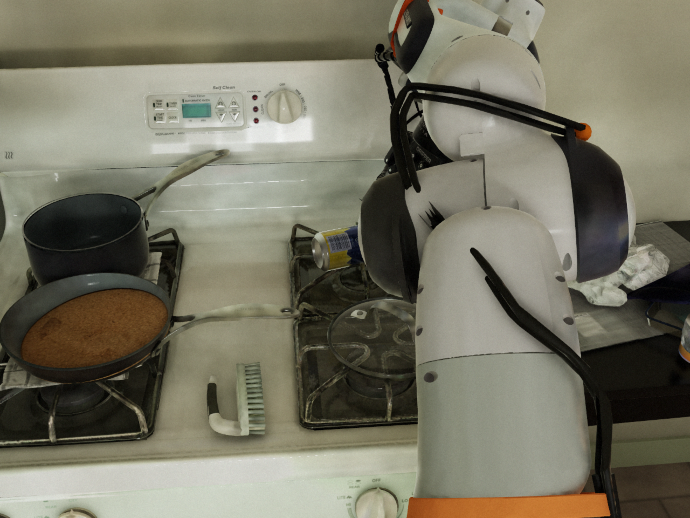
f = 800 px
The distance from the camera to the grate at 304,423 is 0.95 m.
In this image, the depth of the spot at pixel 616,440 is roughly 2.07 m.
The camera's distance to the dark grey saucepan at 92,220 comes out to 1.21 m.
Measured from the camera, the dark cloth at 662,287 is 1.43 m away.
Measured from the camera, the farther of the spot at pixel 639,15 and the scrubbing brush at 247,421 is the spot at pixel 639,15.
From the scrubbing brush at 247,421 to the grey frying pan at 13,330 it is 0.32 m.
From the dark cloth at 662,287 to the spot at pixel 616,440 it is 0.77 m.
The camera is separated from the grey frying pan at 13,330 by 1.00 m.
